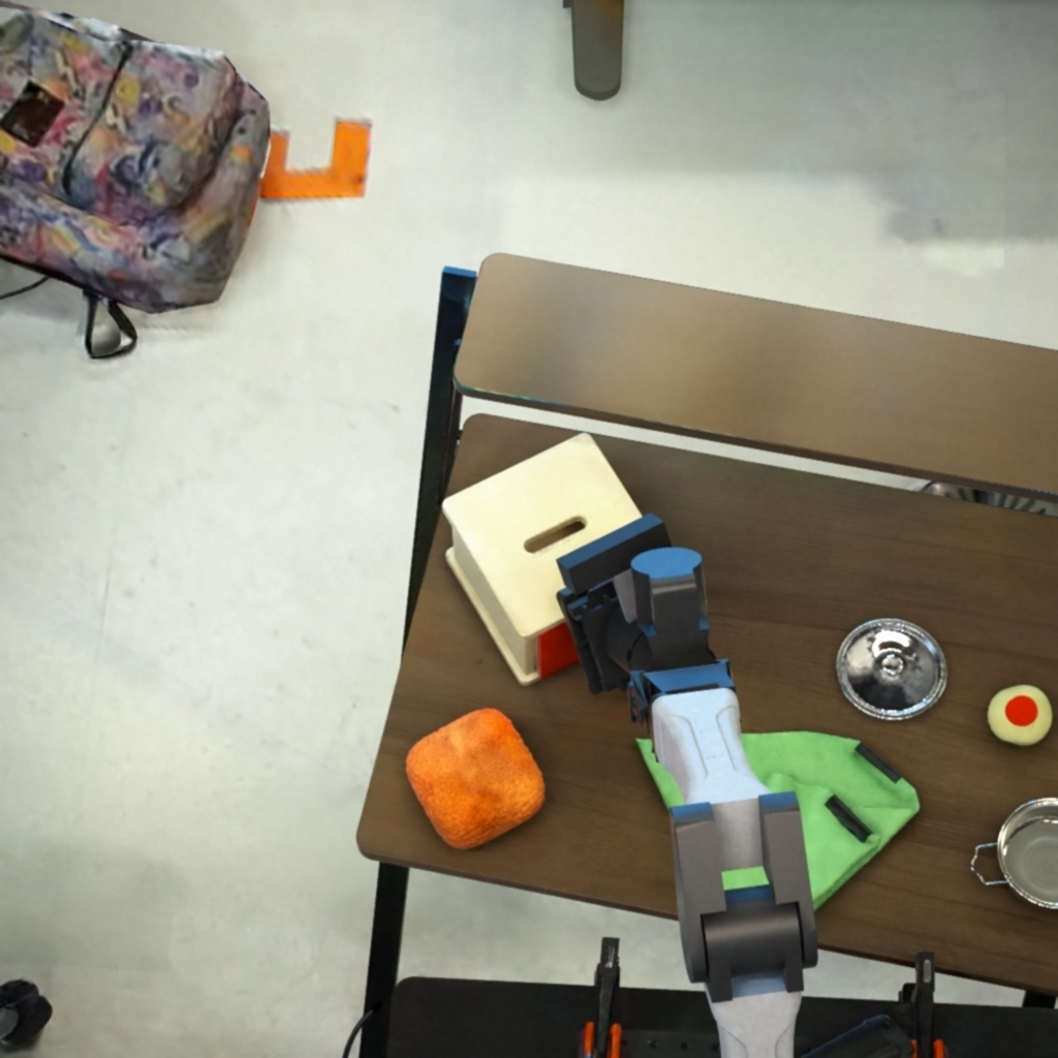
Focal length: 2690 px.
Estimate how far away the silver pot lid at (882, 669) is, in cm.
239.9
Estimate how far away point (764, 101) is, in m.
3.566
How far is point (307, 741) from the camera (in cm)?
314.5
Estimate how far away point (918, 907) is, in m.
2.292
